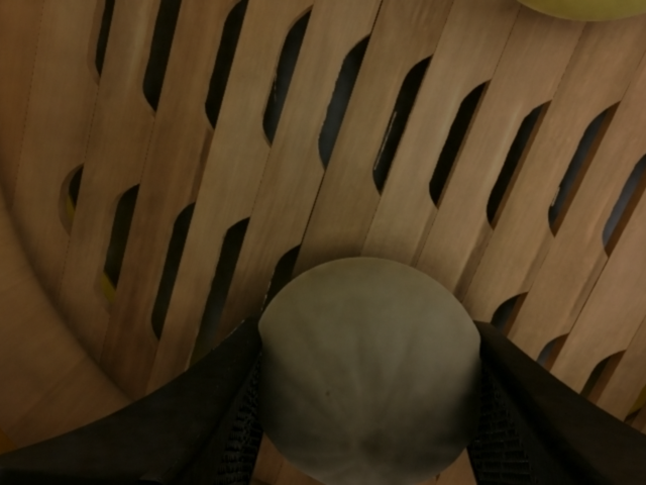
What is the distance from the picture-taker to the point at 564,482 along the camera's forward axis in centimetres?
6.3

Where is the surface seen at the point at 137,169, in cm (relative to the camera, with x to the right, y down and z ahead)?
(-4.4, -1.7, 11.9)

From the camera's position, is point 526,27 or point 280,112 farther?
point 280,112

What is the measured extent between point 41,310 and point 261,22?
8.7cm

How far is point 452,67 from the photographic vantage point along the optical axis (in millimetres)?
109

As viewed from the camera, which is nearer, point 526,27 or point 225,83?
point 526,27

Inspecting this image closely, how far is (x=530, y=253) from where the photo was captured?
11.9 cm

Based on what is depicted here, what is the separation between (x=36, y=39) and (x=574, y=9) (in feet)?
0.361

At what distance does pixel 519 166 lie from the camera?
116 millimetres

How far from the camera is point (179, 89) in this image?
0.114m

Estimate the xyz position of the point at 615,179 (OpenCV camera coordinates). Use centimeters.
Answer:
(6.5, -1.4, 11.3)

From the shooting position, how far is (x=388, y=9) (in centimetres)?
10.7

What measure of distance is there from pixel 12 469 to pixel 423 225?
0.297ft

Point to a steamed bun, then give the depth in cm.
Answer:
(336, 336), 9.4 cm

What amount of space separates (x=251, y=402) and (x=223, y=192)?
1.94 inches

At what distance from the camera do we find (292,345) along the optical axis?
0.097 metres

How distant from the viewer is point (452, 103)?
0.364 feet

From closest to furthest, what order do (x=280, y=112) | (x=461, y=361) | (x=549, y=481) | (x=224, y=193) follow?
1. (x=549, y=481)
2. (x=461, y=361)
3. (x=224, y=193)
4. (x=280, y=112)
